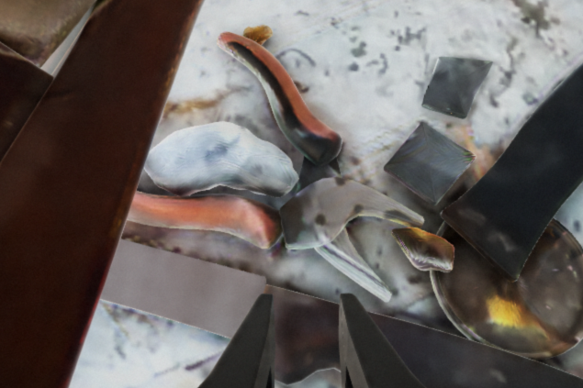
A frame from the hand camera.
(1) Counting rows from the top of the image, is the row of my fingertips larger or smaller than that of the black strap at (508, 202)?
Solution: larger
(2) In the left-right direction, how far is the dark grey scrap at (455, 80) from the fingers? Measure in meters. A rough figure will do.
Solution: right: 0.09 meters
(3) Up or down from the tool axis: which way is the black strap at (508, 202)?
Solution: down
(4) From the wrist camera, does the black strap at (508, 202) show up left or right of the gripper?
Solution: right
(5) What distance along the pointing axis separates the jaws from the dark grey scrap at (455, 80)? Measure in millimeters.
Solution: 174 millimeters
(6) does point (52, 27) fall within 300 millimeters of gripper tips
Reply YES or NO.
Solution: YES
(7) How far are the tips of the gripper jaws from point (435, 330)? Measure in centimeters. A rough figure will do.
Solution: 11 centimeters
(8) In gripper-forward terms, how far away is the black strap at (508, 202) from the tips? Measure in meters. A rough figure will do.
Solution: 0.11 meters
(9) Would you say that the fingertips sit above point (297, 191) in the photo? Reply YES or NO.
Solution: NO
